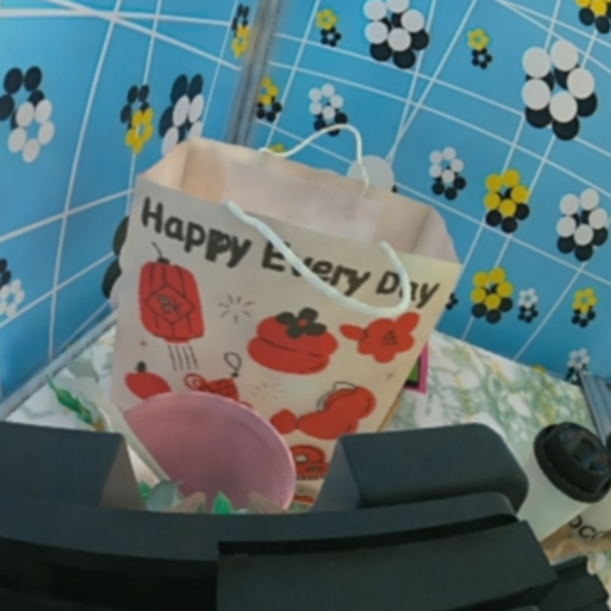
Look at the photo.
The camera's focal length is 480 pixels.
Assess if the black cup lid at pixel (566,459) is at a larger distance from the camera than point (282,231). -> yep
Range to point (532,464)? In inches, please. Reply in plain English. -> Looking through the camera, point (532,464) is about 15.0 in away.
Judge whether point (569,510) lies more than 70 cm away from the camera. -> nope
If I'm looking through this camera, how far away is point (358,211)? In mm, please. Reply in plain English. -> In camera coordinates, point (358,211) has a depth of 384 mm.
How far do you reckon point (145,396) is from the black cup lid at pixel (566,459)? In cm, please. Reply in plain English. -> As the crow flies, point (145,396) to the black cup lid at pixel (566,459) is 34.8 cm.
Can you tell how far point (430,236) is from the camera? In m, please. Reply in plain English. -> The range from the camera to point (430,236) is 0.367 m.
